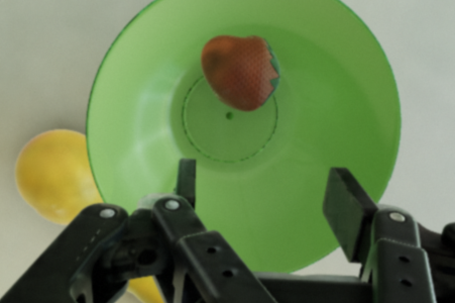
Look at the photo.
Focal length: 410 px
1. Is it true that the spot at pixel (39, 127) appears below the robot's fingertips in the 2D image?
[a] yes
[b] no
b
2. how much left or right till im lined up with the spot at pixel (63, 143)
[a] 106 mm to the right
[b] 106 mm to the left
b
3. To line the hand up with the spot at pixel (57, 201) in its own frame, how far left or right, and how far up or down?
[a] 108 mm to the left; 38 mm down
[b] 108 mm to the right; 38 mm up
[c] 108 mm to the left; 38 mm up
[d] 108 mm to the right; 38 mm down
a
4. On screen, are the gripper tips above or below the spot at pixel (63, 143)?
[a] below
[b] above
a
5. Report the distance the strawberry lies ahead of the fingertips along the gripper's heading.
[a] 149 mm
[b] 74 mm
b
